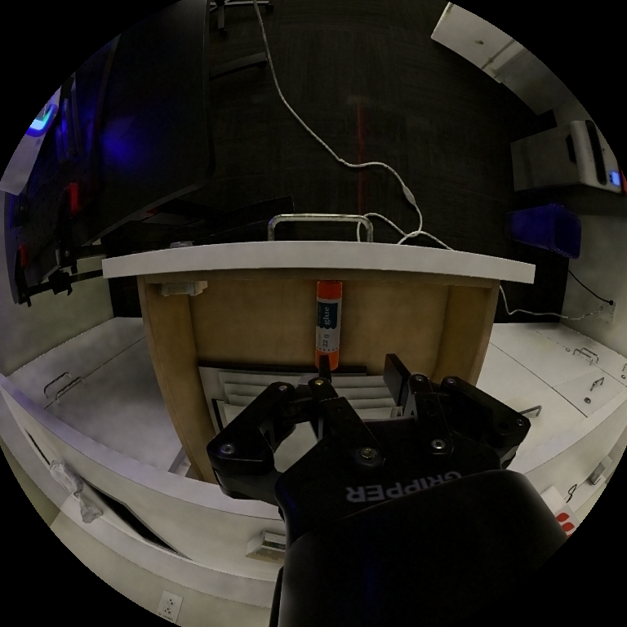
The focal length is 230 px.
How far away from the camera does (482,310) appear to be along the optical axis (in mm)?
200

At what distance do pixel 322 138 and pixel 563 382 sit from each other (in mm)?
1243

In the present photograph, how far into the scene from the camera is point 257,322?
0.930 feet

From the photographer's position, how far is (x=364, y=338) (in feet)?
0.94

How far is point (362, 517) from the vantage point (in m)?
0.03

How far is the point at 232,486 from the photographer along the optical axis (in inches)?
2.59

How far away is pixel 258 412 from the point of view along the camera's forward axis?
0.300 feet

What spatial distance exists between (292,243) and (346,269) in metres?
0.05

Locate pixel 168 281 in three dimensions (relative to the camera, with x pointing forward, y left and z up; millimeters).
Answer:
(186, 134, 30)

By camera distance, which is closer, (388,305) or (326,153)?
(388,305)

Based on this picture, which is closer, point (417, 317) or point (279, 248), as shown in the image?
point (279, 248)

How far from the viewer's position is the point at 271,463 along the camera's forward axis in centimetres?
6.9

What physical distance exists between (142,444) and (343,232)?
0.94m

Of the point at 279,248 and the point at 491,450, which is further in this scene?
the point at 279,248

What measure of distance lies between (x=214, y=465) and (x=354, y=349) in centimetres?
24.3

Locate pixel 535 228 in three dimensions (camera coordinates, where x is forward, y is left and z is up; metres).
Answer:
(0.617, -0.931, 0.357)

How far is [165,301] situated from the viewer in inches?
8.83
